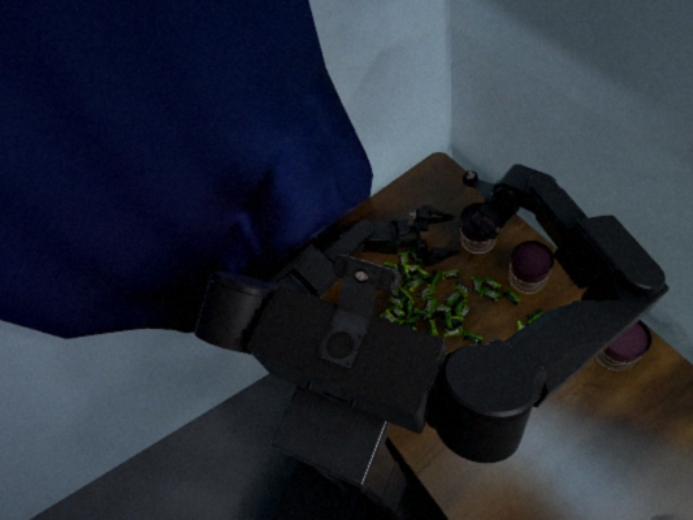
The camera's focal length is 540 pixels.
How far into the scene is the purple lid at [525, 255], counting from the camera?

1273 millimetres

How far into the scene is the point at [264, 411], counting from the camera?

2054 millimetres

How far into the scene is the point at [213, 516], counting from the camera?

1899 millimetres

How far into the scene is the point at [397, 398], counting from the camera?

711 millimetres

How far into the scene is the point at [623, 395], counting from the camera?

1174 millimetres

